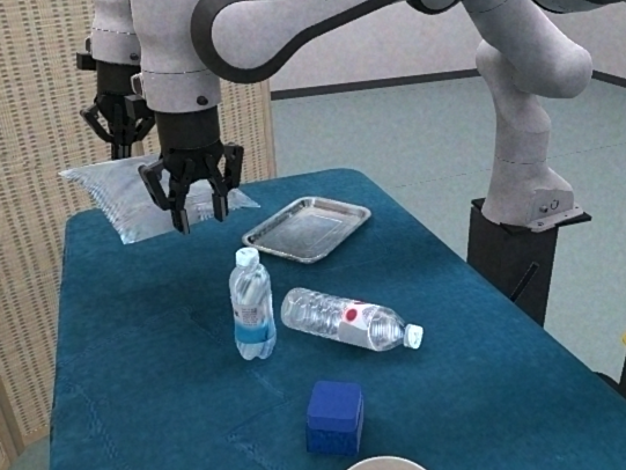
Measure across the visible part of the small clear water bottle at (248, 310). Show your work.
Actual size ≈ 5.3 cm
Edges: (233, 312), (271, 308)
Size in the image = √((271 − 233)² + (312 − 308)²) = 38 px
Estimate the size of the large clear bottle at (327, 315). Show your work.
Actual size ≈ 19.3 cm
Edges: (282, 304), (403, 334)
Size in the image = √((403 − 282)² + (334 − 304)²) = 125 px
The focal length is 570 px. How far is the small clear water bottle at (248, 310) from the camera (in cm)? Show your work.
Depth = focal length × actual size ÷ size in the image = 570 × 5.3 ÷ 38 = 79.5 cm
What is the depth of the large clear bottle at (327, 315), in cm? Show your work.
Depth = focal length × actual size ÷ size in the image = 570 × 19.3 ÷ 125 = 88.0 cm
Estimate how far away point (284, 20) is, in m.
0.565
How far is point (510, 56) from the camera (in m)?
1.061
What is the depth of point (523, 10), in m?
1.006
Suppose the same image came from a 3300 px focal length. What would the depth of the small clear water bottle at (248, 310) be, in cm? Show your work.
Depth = focal length × actual size ÷ size in the image = 3300 × 5.3 ÷ 38 = 460.3 cm
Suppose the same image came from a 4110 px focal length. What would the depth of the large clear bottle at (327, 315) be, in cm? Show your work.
Depth = focal length × actual size ÷ size in the image = 4110 × 19.3 ÷ 125 = 634.6 cm
